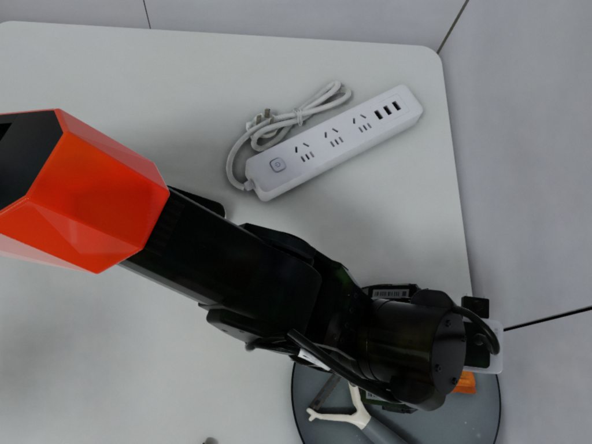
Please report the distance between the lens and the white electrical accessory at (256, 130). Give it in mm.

The distance between the lens and the white electrical accessory at (256, 130) is 610 mm.

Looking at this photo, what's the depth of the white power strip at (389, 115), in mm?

The white power strip at (389, 115) is at a depth of 627 mm.

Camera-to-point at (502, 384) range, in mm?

From the viewpoint of this photo, the point at (502, 384) is 531 mm away.

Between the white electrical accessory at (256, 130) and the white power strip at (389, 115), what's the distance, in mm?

Straight-line distance, the white electrical accessory at (256, 130) to the white power strip at (389, 115): 168 mm.

